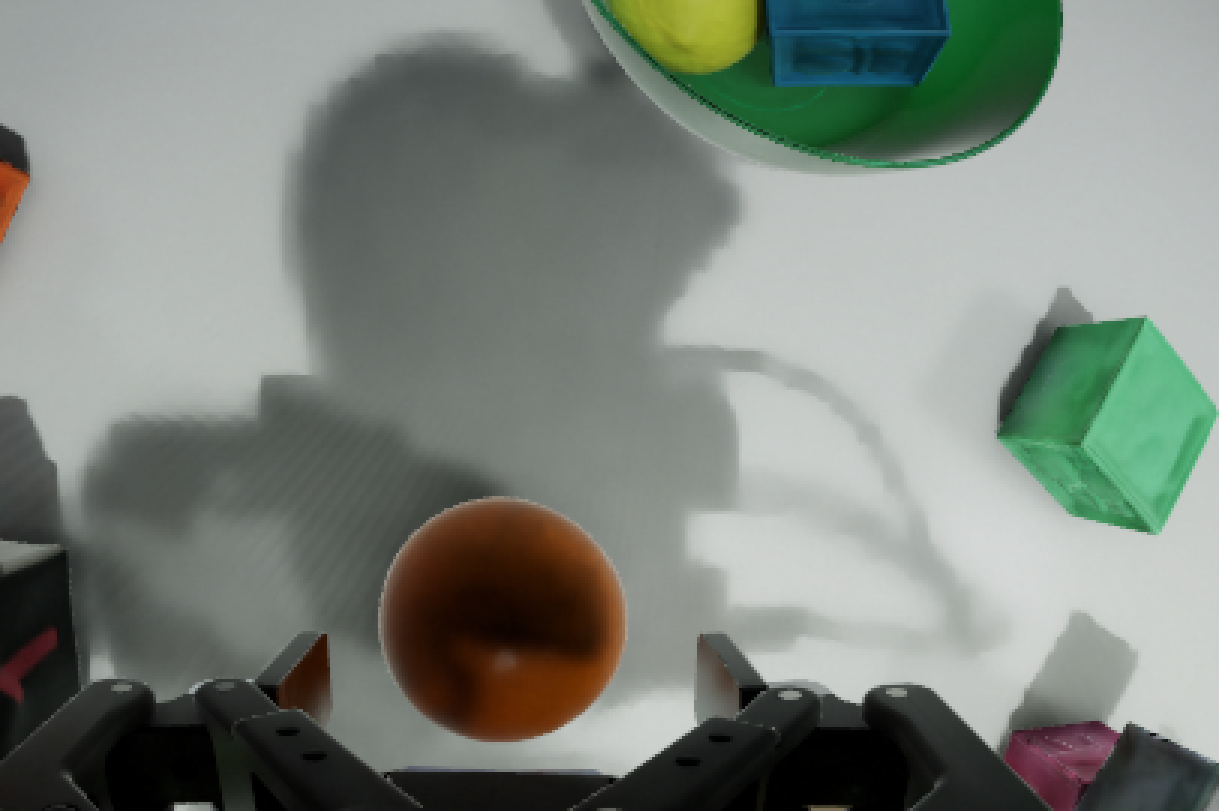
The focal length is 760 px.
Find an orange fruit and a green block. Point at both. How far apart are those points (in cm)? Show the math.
Orange fruit: at (475, 665), depth ~ 18.0 cm
Green block: at (1100, 443), depth ~ 19.8 cm
Gap in the image plane ~ 20.5 cm
Depth gap = 19.8 - 18.0 = 1.8 cm
Straight-line distance = sqrt(gap in the image plane**2 + depth gap**2) = sqrt(20.5**2 + 1.8**2) = 20.6 cm
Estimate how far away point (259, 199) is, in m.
0.249
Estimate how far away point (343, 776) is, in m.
0.086
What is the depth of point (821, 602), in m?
0.251
